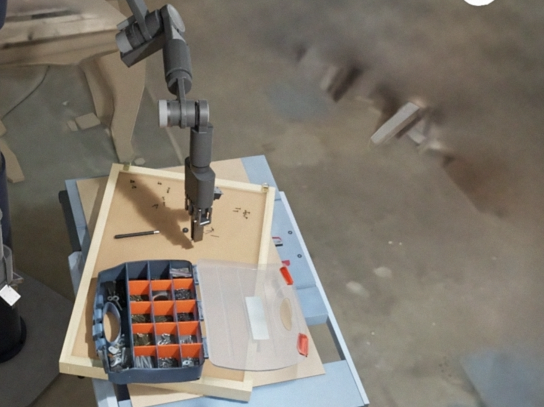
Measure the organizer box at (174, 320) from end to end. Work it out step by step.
Actual size ~ 45.9 cm
Opposite edges: (92, 322), (304, 318)
Size in the image = sqrt((304 - 92)**2 + (322 - 318)**2) = 212 px
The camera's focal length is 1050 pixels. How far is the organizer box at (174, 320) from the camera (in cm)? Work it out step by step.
Depth = focal length * actual size / size in the image = 1050 * 45.9 / 212 = 227.3 cm
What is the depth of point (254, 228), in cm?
250.7
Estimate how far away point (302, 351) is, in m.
2.244
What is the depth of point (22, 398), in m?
3.068
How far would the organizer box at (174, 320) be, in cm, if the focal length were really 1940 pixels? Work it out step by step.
Depth = focal length * actual size / size in the image = 1940 * 45.9 / 212 = 420.0 cm
